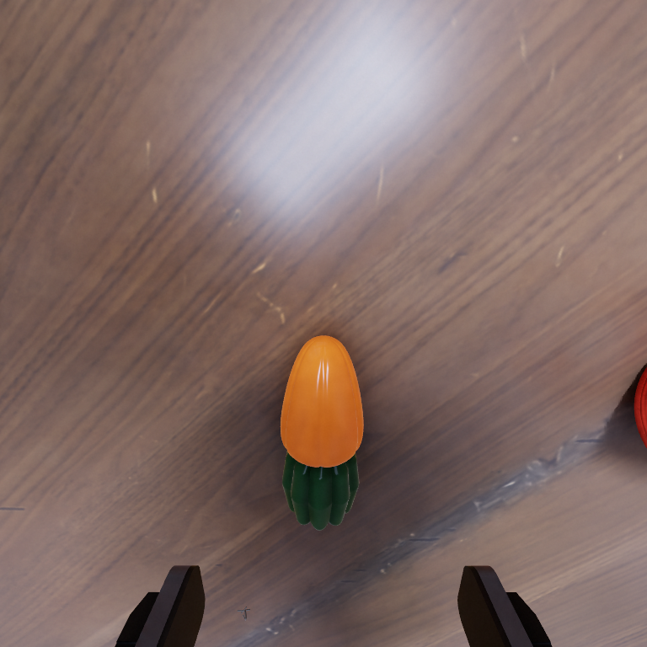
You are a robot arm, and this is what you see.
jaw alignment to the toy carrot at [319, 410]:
0 cm left, then 3 cm up
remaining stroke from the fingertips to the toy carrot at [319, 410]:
4 cm
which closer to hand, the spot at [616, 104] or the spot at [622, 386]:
the spot at [622, 386]
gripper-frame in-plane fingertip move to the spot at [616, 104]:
11 cm right, then 15 cm up
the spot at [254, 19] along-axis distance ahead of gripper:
7 cm
